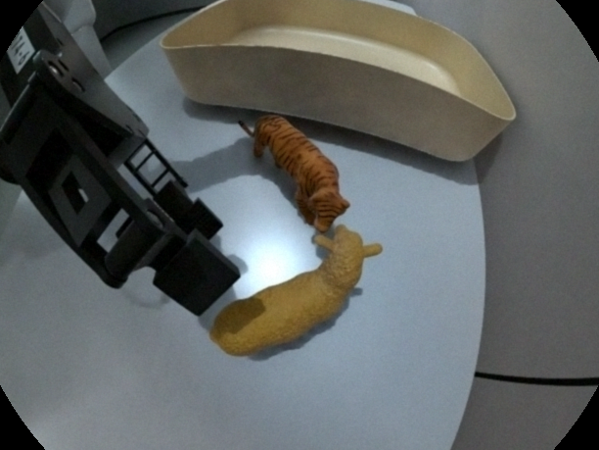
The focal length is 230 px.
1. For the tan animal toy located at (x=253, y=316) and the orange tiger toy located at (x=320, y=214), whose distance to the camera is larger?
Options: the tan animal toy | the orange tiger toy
the orange tiger toy
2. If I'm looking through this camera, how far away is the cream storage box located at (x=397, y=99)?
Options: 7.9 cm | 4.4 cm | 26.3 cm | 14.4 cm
14.4 cm
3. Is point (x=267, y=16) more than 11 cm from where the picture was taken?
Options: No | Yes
Yes
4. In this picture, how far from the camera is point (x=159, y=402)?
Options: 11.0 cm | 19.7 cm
11.0 cm
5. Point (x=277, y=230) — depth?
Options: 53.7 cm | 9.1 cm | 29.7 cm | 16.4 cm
16.4 cm
